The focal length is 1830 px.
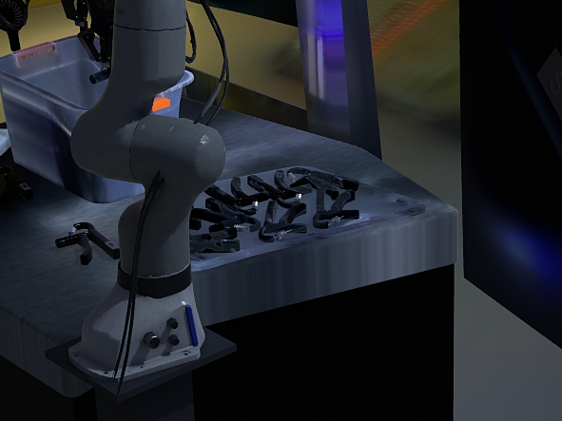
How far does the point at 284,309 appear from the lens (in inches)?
131.45

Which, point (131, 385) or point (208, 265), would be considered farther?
point (208, 265)

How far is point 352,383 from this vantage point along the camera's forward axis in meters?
3.470

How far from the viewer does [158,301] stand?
2860 mm

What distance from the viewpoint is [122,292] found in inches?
113.30

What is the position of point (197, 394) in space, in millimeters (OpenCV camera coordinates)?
(-152, 335, 3323)

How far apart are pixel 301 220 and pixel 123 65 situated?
742 millimetres

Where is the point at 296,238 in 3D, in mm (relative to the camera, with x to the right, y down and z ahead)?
(28, 50, 3306)

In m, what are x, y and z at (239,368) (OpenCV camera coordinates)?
(-0.077, 0.289, 3.342)

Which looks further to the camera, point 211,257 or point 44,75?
point 44,75

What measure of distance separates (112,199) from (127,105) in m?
0.749

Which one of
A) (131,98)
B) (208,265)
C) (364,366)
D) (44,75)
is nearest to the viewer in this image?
(131,98)

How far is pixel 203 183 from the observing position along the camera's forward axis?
9.067 feet

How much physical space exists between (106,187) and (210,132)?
2.492 ft

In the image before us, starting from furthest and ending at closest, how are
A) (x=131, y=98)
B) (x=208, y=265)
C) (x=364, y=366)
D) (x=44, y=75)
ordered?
(x=44, y=75) → (x=364, y=366) → (x=208, y=265) → (x=131, y=98)

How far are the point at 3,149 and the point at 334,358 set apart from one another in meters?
0.839

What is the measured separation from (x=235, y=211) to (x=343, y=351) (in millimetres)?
334

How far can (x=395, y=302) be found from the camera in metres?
3.444

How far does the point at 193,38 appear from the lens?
10.886 feet

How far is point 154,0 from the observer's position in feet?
8.886

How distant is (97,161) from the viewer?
2804 mm

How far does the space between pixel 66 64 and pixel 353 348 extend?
865mm
